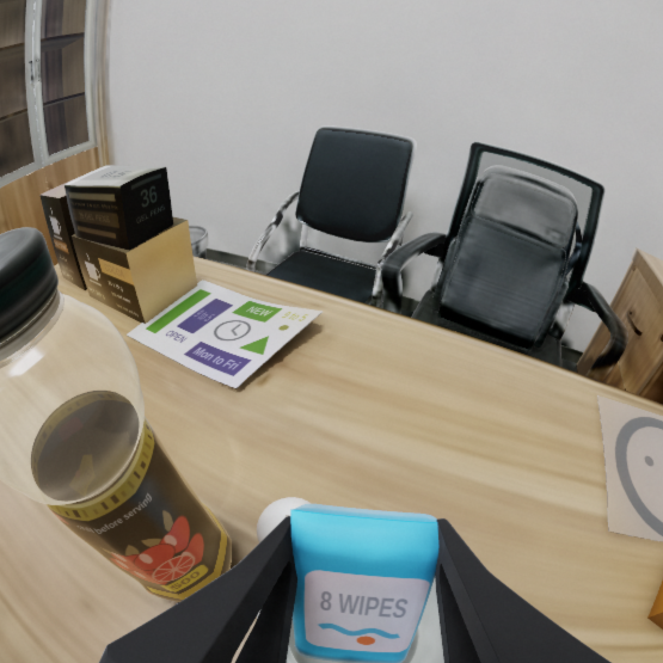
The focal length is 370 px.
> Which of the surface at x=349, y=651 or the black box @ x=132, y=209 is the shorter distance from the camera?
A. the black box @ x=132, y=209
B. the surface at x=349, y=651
B
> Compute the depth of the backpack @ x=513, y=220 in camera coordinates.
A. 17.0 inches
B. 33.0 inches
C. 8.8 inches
B
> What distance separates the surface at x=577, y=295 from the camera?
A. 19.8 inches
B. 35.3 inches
B
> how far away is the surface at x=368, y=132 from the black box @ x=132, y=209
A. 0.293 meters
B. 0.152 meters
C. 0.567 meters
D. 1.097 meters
D
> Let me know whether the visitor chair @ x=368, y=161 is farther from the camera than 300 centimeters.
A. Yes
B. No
B
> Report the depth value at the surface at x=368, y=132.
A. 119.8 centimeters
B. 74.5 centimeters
A
